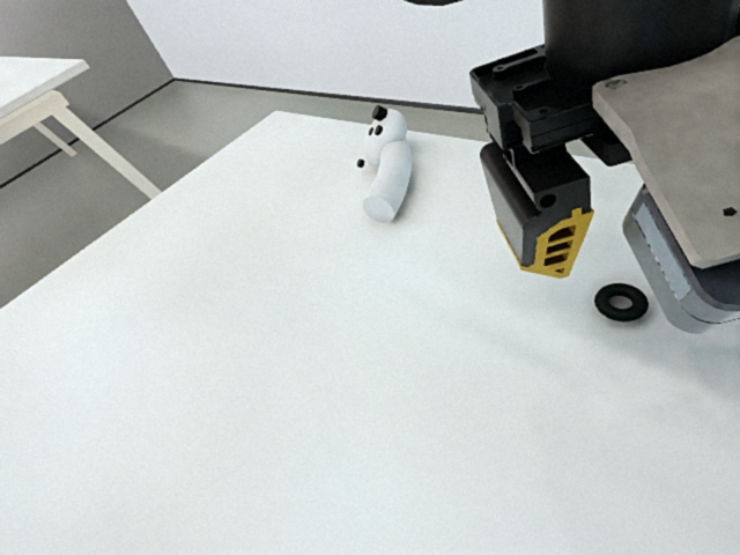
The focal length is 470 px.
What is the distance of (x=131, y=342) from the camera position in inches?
15.60

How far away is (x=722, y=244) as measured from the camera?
106mm

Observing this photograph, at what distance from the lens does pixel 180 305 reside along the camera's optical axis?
410 millimetres

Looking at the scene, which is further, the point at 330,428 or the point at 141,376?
the point at 141,376

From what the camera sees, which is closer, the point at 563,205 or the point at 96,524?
the point at 563,205

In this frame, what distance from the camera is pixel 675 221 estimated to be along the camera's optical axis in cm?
11.2

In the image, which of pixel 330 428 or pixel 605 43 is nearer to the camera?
pixel 605 43

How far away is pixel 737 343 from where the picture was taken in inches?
9.08

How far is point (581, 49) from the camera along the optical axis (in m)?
0.147

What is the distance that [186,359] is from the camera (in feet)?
1.176

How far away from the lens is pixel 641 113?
0.126 meters

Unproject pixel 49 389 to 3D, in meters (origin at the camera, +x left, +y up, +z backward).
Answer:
(0.268, -0.093, -0.389)

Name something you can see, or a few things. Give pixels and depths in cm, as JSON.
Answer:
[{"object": "black ring", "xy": [638, 308], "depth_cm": 25.4}, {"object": "white curved cylinder", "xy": [392, 163], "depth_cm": 40.2}]

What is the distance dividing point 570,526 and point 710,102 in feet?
0.565

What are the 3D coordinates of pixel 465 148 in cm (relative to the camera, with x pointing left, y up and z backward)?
(-8.9, 12.1, -43.5)

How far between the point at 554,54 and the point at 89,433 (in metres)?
0.372

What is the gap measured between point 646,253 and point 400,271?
22.3 cm

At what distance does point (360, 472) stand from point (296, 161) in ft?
1.244
